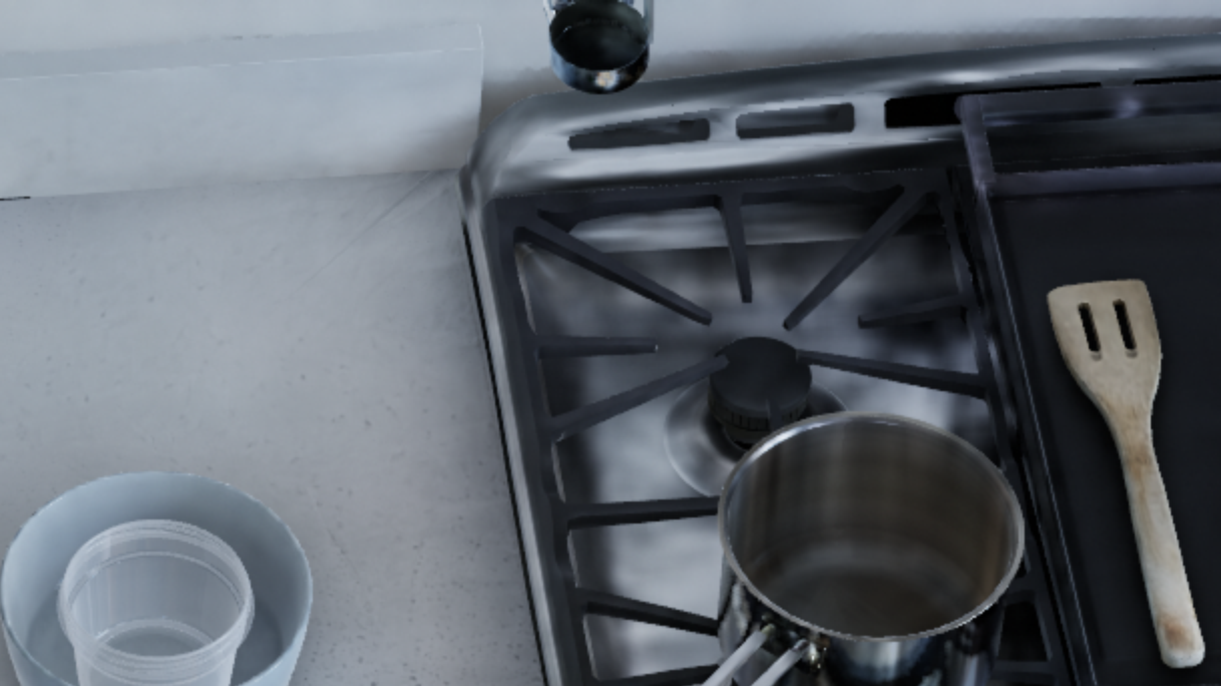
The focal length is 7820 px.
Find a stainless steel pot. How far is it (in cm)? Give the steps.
Position in the image: (899, 620)
Edges: (722, 574), (996, 658)
Size in pixels = √((996 − 722)² + (658 − 574)²) = 287 px
Actual size ≈ 16.2 cm
Distance = focal length × actual size ÷ size in pixels = 7820 × 16.2 ÷ 287 = 441.4 cm
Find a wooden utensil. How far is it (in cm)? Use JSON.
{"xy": [1167, 590], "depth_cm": 440.3}
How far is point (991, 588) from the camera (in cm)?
440.6
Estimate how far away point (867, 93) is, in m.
4.67
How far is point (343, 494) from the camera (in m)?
4.55
